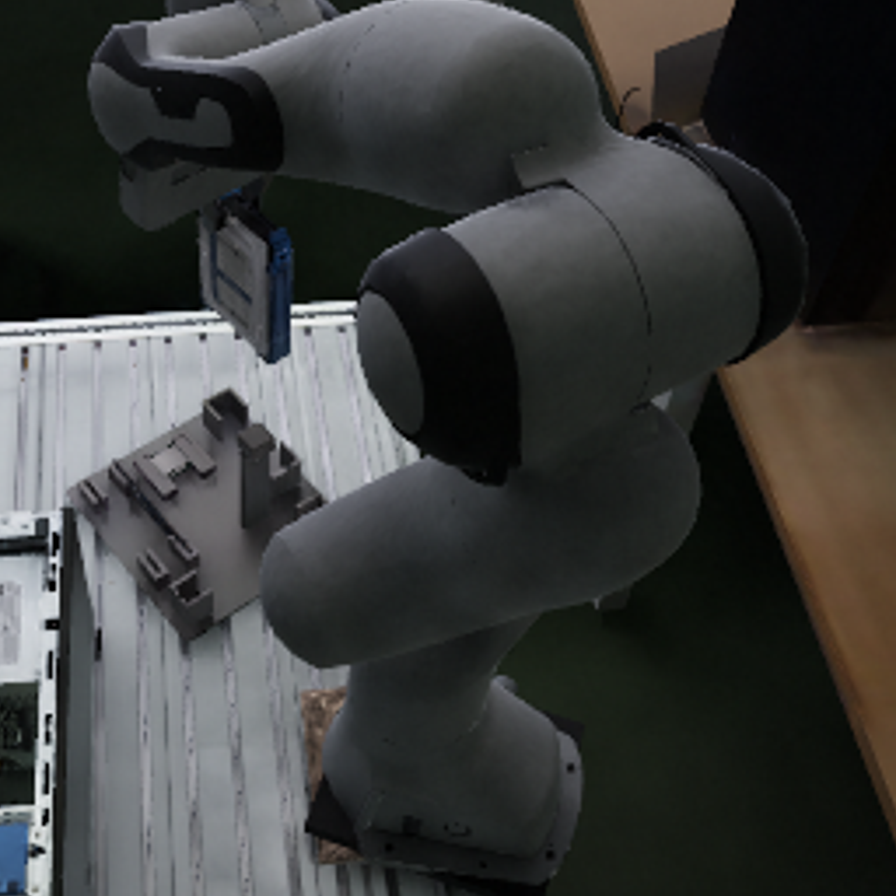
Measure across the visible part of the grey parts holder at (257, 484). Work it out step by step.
Physical size ~ 20.3 cm
Edge pixels: (129, 570), (286, 444)
Size in pixels = sqrt((286 - 129)**2 + (570 - 444)**2) = 201 px
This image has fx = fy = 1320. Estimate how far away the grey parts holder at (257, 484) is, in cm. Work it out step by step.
Distance = focal length * physical size / size in pixels = 1320 * 20.3 / 201 = 133.3 cm
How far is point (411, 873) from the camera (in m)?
1.104
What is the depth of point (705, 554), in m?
2.281
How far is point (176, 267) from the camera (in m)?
2.720
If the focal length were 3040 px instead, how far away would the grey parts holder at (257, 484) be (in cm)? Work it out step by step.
Distance = focal length * physical size / size in pixels = 3040 * 20.3 / 201 = 307.0 cm
